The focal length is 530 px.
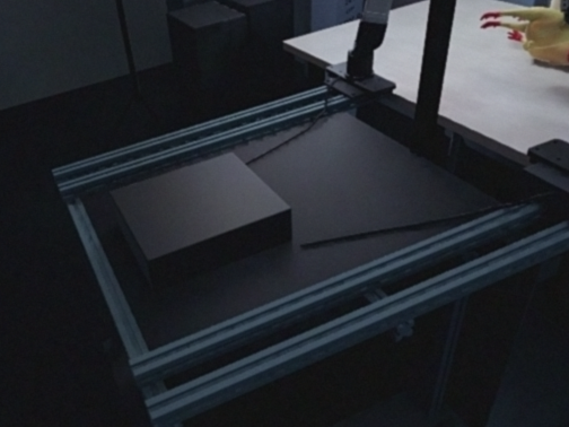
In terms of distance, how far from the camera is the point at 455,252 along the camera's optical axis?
0.91 metres

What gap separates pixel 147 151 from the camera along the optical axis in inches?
47.18

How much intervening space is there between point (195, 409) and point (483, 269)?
46.7cm

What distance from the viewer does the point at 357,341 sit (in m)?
0.76

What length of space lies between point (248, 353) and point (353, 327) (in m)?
0.32

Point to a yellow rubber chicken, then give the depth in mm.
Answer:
(553, 28), 1272 mm

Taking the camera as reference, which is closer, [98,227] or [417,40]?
[98,227]

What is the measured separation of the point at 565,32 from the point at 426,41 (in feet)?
1.38

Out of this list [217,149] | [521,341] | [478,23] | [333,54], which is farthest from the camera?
[478,23]

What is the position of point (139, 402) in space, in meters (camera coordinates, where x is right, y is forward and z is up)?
(-0.348, 1.225, -0.455)

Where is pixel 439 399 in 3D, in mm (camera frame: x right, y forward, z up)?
(318, 1196, -394)

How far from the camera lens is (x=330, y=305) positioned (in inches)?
32.03

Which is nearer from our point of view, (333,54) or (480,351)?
(480,351)

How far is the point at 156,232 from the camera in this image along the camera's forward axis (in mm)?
855

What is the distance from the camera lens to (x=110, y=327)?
129.4 centimetres

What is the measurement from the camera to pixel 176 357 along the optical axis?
0.70 m

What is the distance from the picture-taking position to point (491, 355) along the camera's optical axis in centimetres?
106.6

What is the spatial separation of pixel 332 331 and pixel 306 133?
1.997 ft
